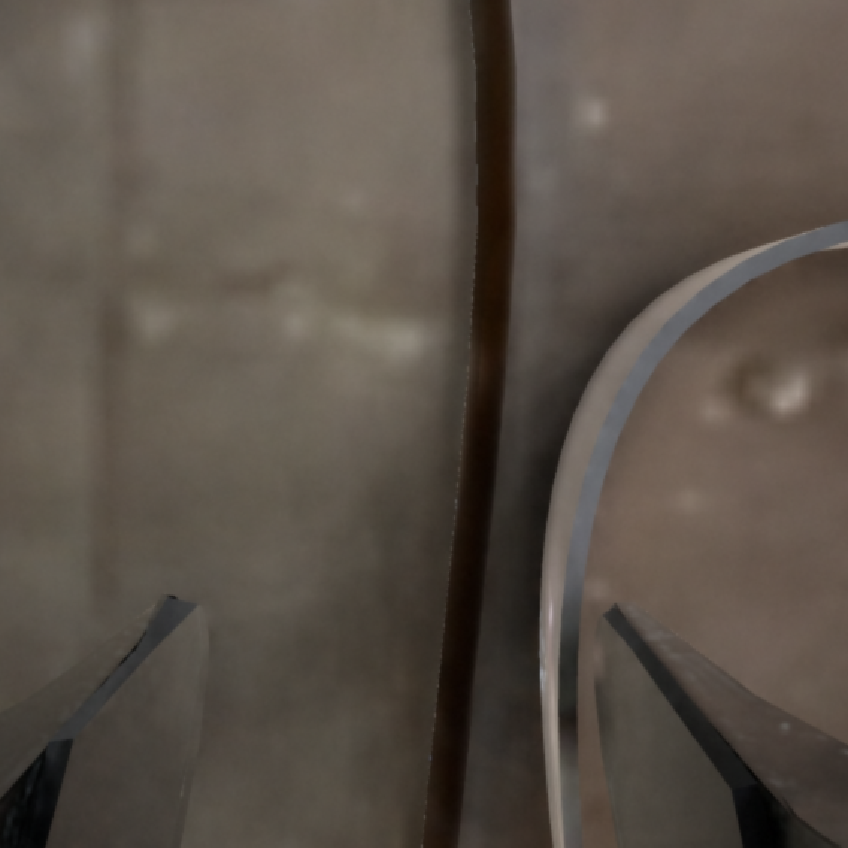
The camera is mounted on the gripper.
Q1. Which is nearer to the fingertips of the gripper, pixel (583, 417) or pixel (482, 24)? Tell me briefly.
A1. Between pixel (583, 417) and pixel (482, 24), the closer to the fingers is pixel (583, 417).

Q2. Determine how far the end effector tips are from pixel (512, 57). I need it in inches. Tell me briefly.
A2. The gap from the gripper tips to pixel (512, 57) is around 3.2 inches.

